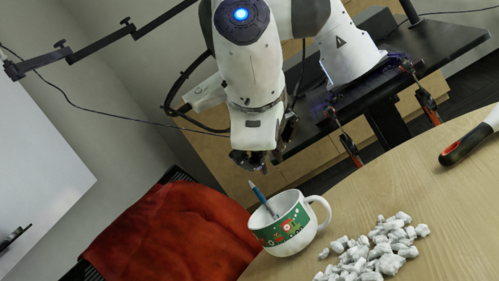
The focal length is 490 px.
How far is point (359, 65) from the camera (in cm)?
128.7
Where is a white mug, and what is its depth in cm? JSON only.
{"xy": [300, 223], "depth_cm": 89.0}
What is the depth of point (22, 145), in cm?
216.3
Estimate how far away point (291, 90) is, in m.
1.868
